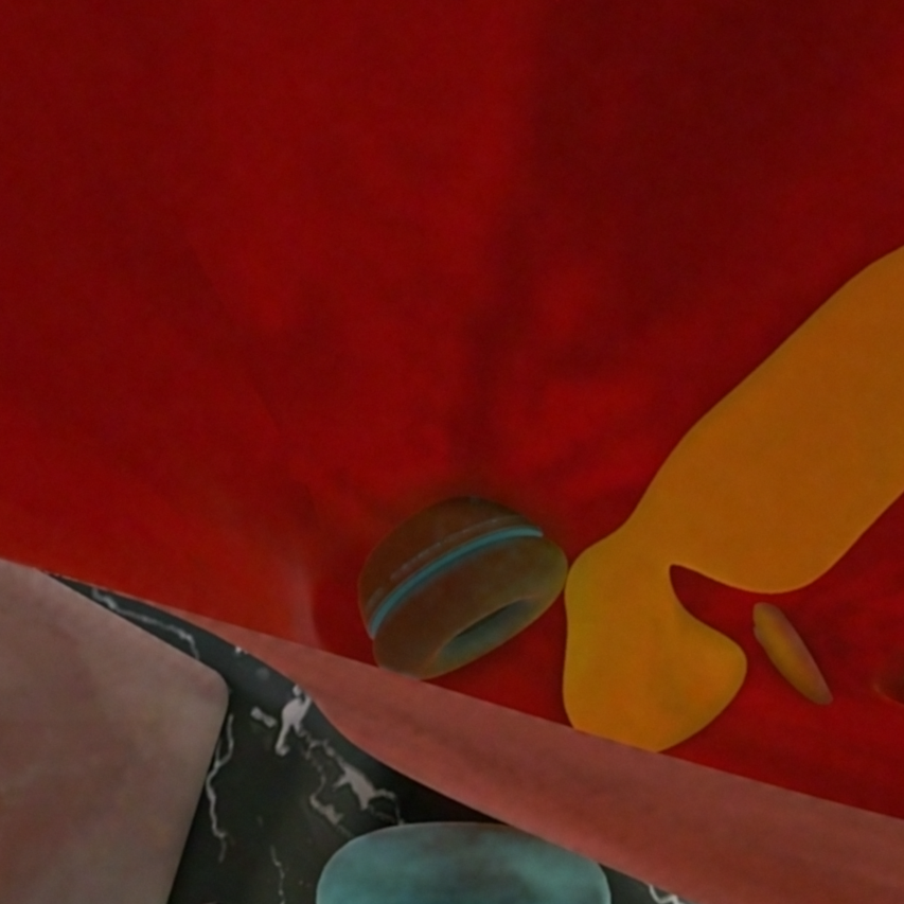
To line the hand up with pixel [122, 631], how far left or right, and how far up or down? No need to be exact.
Left: 10 cm, up: 3 cm
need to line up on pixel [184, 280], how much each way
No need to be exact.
Left: 4 cm, up: 12 cm
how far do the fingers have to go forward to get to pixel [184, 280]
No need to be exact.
3 cm
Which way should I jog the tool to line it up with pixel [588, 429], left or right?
Right
